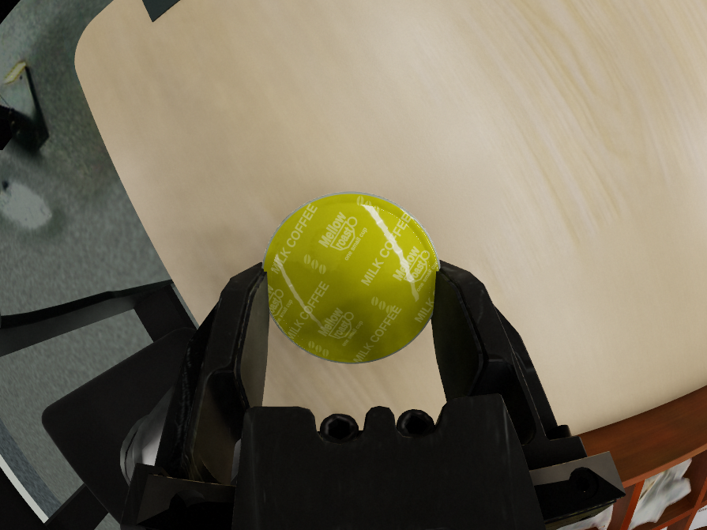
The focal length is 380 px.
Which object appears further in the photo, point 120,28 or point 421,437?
point 120,28

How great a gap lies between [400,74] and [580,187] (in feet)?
0.337

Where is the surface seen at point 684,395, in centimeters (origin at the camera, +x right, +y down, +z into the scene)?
(22.1, 8.7, 17.8)

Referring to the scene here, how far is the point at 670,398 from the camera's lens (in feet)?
0.589

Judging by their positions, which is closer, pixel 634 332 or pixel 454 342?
pixel 454 342

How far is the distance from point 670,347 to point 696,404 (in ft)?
0.159

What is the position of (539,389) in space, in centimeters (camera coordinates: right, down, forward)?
(4.1, 2.8, 7.6)

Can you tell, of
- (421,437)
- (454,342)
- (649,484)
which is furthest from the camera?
(649,484)

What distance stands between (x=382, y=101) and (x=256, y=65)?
2.52 inches

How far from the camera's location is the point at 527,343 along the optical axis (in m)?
0.179

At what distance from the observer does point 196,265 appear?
0.601 ft

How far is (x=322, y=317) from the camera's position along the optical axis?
113 millimetres

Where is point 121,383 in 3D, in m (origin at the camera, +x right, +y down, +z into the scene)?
(-0.328, 0.171, 0.457)

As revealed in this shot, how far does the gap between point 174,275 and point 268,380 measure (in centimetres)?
7.4

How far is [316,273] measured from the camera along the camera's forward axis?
0.359ft

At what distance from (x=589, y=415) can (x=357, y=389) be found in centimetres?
14.0

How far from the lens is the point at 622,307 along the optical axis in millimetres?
172

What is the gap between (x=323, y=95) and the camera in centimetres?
16.4

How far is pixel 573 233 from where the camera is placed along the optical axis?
0.167m

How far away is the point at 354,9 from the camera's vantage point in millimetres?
155

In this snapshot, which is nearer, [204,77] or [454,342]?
[454,342]

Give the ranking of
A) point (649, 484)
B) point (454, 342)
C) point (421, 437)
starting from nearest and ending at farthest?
1. point (421, 437)
2. point (454, 342)
3. point (649, 484)

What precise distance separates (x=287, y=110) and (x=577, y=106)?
14.3cm
